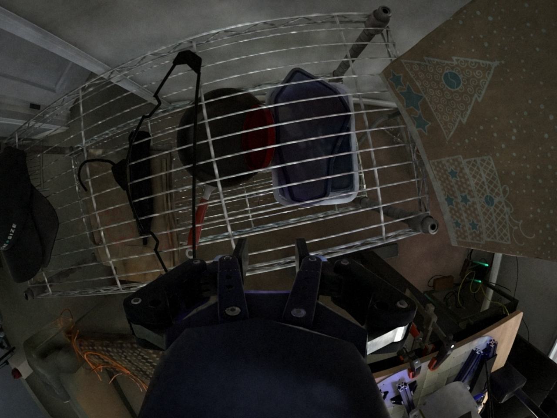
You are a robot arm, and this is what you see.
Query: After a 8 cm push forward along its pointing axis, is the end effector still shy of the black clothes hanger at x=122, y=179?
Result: yes
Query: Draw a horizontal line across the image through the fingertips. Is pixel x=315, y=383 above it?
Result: No.
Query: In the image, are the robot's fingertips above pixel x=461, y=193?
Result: No.
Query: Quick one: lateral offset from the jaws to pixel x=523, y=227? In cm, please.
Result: Just about 30.6 cm to the right.
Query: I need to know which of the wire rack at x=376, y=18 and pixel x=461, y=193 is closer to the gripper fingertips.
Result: That would be pixel x=461, y=193.
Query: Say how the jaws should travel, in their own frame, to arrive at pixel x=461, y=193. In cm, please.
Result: The TCP reaches pixel x=461, y=193 after a tool-frame translation of 26.4 cm to the right, 2.9 cm up and 10.3 cm forward.
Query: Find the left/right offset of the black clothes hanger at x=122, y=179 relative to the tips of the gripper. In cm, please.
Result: Estimate: 24.2 cm to the left.
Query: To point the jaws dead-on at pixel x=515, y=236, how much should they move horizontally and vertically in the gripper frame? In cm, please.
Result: Move 30.9 cm to the right and 0.9 cm down to align with pixel x=515, y=236.
